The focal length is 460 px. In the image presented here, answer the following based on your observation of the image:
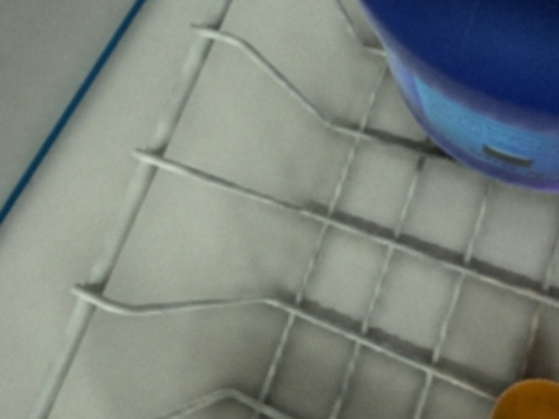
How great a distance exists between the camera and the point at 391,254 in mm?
212

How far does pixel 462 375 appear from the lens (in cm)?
19.6

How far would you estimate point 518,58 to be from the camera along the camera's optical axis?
0.280 feet

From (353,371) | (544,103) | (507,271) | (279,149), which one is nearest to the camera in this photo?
(544,103)

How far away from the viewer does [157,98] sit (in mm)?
285

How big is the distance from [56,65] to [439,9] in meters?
0.251

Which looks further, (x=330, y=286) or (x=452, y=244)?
(x=330, y=286)

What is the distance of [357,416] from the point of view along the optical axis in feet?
0.701

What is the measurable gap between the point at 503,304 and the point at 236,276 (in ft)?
0.433

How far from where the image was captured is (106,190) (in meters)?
0.290

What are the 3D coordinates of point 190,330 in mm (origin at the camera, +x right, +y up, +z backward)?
(-42, -60, -255)

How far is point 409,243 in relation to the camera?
0.698 feet

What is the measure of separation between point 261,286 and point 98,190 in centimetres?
11.8

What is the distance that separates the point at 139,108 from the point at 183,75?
0.462ft

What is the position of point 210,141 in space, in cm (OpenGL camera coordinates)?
(-3.6, 3.9, -26.6)

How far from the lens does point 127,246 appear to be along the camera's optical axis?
0.912 ft

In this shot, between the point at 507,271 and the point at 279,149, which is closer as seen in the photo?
the point at 507,271
